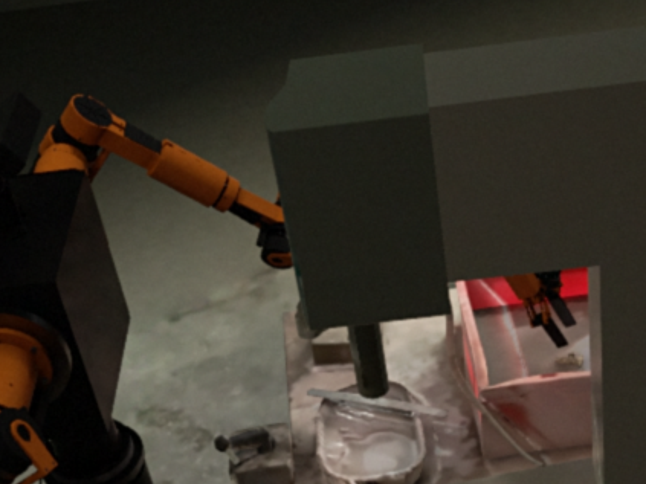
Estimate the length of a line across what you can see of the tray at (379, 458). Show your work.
Physical span ≈ 19.3 cm
Edges: (316, 442), (424, 462)
Apparent span = √((424 − 316)² + (462 − 442)²) = 110 px
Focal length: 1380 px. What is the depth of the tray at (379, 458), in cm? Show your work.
Depth = focal length × physical span ÷ apparent span = 1380 × 19.3 ÷ 110 = 242.1 cm
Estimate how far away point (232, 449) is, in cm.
234.9
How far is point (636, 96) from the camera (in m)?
1.65
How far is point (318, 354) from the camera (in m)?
2.61
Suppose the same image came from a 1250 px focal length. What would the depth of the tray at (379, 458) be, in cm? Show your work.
Depth = focal length × physical span ÷ apparent span = 1250 × 19.3 ÷ 110 = 219.3 cm
